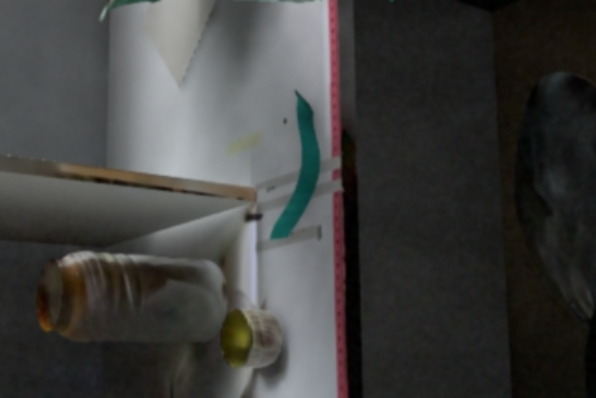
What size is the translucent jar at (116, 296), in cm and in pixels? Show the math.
Actual size ≈ 18.1 cm
Edges: (36, 296), (228, 296)
Apparent size = 228 - 36 = 192 px
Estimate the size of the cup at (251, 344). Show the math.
Actual size ≈ 5.2 cm
Edges: (251, 309), (251, 367)
Apparent size = 367 - 309 = 58 px
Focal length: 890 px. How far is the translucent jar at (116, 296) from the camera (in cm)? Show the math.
Depth = focal length · actual size / apparent size = 890 · 18.1 / 192 = 83.9 cm
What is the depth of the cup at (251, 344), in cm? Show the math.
Depth = focal length · actual size / apparent size = 890 · 5.2 / 58 = 79.8 cm
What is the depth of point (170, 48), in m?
1.034
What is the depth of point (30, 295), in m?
1.076
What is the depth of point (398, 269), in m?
1.449
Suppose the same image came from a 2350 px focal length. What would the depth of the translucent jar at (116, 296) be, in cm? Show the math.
Depth = focal length · actual size / apparent size = 2350 · 18.1 / 192 = 221.5 cm
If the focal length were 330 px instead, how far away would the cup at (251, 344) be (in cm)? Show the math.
Depth = focal length · actual size / apparent size = 330 · 5.2 / 58 = 29.6 cm
